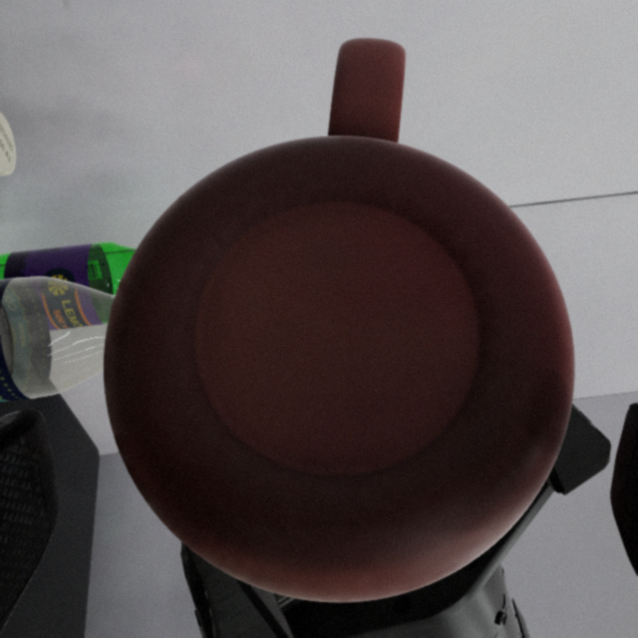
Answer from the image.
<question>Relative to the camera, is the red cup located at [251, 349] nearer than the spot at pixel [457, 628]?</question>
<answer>yes</answer>
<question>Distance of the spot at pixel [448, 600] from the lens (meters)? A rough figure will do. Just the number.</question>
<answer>0.21</answer>
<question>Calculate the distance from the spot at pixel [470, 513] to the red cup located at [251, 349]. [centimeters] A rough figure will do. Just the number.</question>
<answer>5</answer>
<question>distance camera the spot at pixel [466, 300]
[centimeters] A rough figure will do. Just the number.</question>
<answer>12</answer>
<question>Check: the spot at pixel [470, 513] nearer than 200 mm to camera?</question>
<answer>yes</answer>
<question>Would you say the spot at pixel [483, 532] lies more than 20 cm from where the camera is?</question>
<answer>no</answer>
